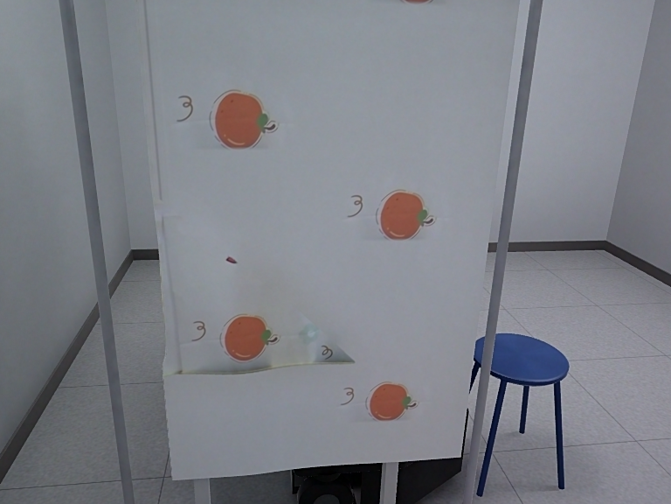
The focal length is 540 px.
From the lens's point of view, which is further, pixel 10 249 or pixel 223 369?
pixel 10 249

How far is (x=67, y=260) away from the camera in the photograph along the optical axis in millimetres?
2554

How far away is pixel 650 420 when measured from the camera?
7.425ft

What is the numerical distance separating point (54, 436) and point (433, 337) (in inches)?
63.68

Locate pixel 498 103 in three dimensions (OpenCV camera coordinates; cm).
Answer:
(32.6, -29.6, 108.3)

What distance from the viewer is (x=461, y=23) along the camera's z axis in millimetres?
1021

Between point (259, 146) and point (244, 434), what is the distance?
2.175ft

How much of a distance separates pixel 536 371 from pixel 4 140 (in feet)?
6.584

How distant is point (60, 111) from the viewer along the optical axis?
8.215ft

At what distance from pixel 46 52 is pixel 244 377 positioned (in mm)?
1929

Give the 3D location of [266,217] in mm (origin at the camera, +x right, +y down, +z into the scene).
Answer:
(-140, -70, 1104)

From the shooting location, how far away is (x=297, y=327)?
119.9 cm

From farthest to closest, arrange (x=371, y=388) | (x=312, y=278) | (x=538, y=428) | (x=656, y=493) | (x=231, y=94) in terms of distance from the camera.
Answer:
(x=538, y=428) > (x=656, y=493) > (x=371, y=388) > (x=312, y=278) > (x=231, y=94)

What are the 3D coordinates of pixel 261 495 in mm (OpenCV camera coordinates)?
(-247, 816, 1816)

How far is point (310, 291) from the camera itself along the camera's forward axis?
1.175 m

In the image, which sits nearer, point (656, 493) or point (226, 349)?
point (226, 349)

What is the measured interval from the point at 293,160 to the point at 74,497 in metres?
1.446

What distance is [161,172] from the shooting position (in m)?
1.036

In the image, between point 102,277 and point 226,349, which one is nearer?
point 102,277

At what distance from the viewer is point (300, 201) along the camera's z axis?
3.619 feet

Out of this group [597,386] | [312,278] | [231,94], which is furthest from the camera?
[597,386]

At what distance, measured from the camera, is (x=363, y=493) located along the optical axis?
166.1cm

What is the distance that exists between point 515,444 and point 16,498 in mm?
1777
